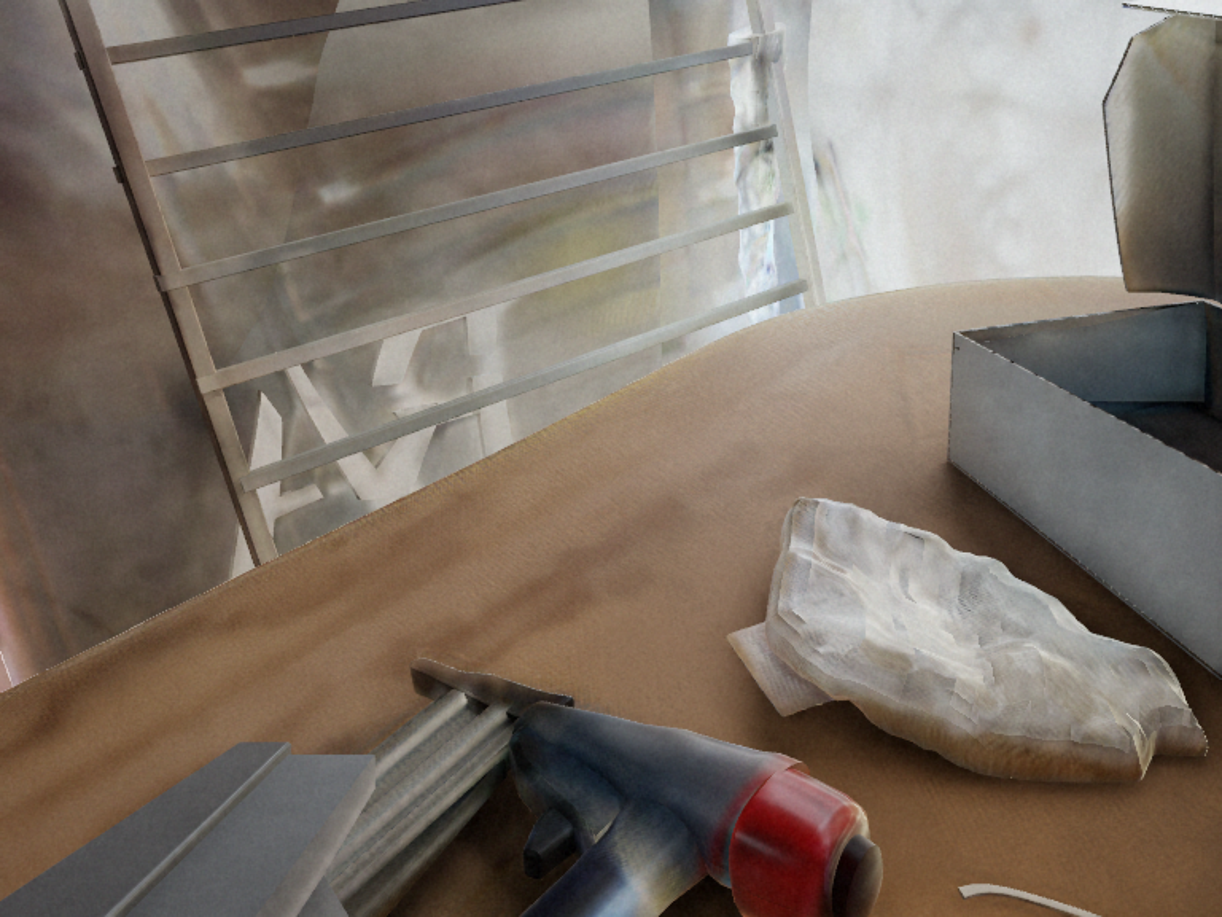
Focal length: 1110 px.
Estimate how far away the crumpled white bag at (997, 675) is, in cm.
47.8
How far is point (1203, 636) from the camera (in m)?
0.536
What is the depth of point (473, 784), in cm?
46.0
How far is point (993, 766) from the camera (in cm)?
48.2
